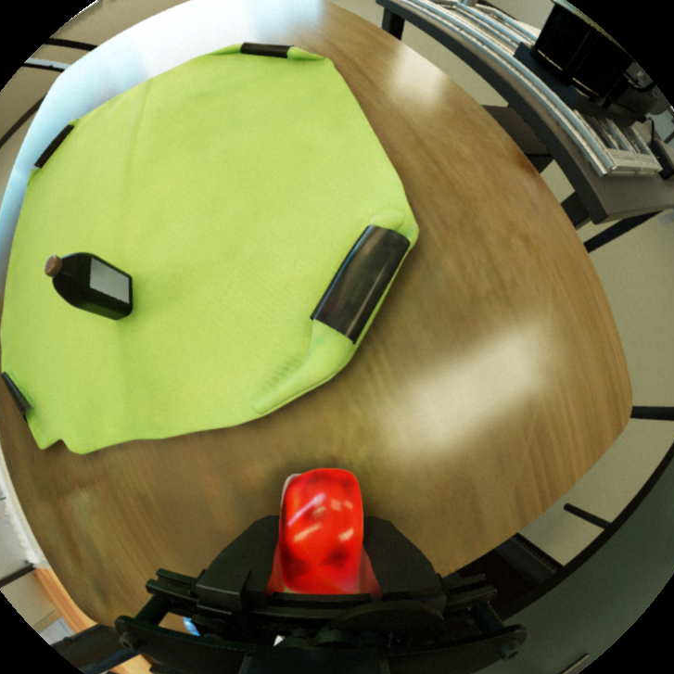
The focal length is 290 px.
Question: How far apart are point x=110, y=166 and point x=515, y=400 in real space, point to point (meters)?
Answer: around 0.272 m

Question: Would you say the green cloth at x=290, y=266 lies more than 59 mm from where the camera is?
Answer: yep

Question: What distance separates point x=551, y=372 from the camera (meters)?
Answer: around 0.113 m

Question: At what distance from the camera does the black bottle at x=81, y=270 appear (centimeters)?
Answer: around 7.4 cm

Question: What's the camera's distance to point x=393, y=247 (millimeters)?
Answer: around 105 mm

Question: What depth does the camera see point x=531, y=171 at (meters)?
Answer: around 0.132 m

